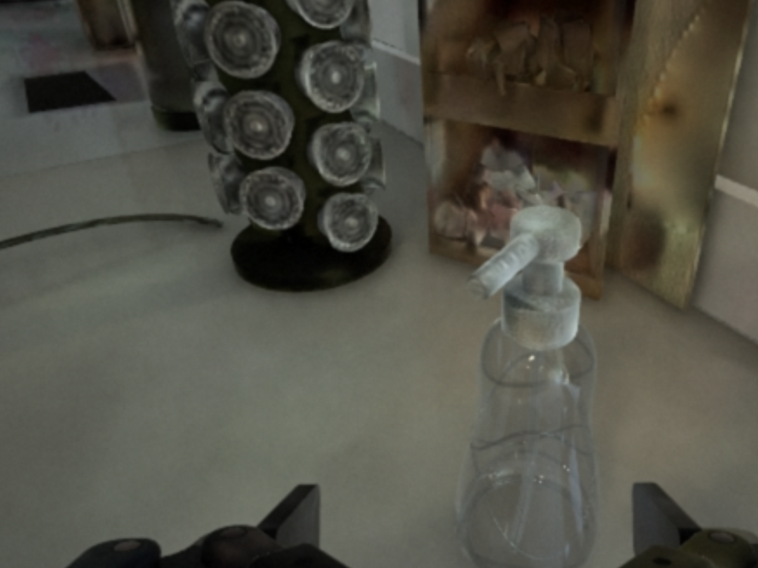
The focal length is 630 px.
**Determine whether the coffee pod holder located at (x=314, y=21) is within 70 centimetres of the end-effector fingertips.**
Yes

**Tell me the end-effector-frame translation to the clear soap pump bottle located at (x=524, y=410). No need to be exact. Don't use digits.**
Right by two centimetres; up by two centimetres; forward by seven centimetres

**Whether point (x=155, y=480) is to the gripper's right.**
No

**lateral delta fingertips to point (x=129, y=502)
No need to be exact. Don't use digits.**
Left by nineteen centimetres

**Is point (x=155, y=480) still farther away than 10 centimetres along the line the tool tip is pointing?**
Yes

